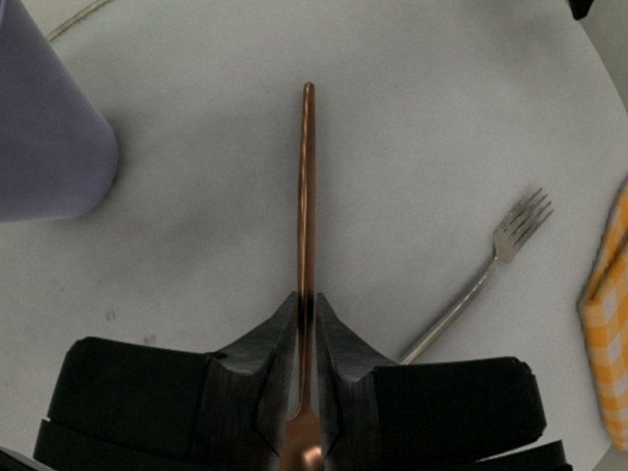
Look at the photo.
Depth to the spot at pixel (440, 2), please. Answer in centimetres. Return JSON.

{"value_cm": 20.2}

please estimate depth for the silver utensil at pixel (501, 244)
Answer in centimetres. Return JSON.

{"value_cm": 20.3}

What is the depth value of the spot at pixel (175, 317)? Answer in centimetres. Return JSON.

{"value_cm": 16.6}

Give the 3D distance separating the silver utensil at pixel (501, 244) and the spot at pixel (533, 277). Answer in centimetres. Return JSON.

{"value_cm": 4.8}

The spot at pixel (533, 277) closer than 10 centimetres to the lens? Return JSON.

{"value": false}

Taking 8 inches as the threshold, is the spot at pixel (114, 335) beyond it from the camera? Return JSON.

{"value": false}

